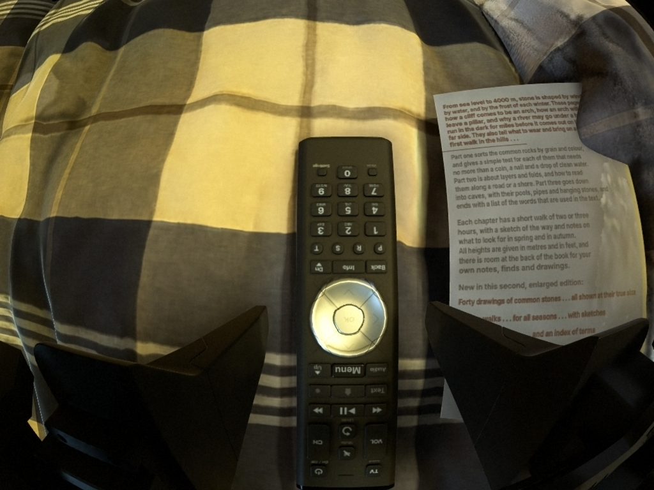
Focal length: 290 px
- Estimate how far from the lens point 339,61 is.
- 157 millimetres
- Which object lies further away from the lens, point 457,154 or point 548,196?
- point 457,154
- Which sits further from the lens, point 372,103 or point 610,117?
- point 372,103
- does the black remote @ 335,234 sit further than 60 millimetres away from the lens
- yes
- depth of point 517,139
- 116 millimetres
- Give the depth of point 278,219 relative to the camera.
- 149 millimetres
